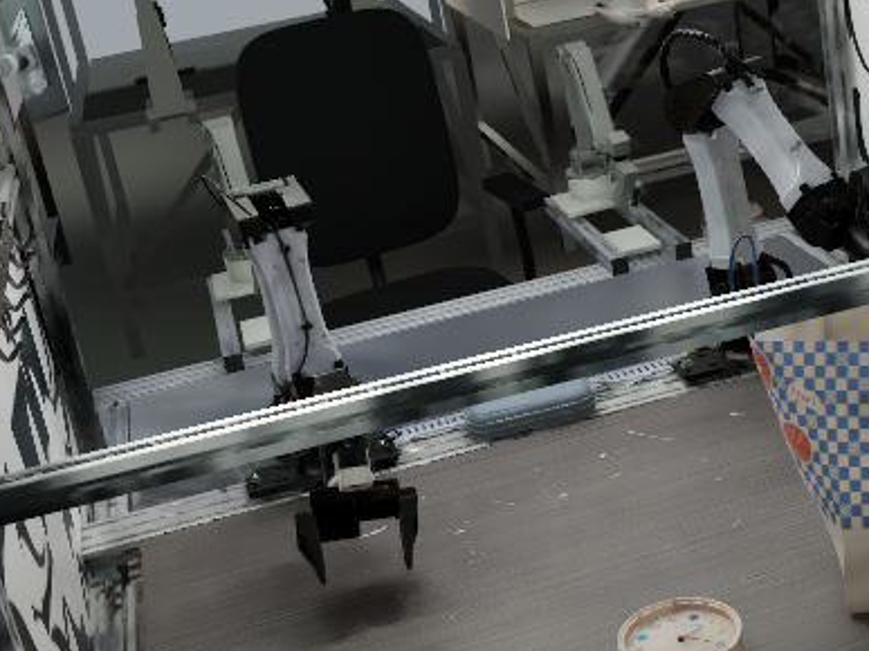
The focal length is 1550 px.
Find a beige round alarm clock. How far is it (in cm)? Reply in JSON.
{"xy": [668, 631], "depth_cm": 154.2}
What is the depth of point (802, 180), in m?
1.945
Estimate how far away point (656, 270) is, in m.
2.626
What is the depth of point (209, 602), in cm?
180.4
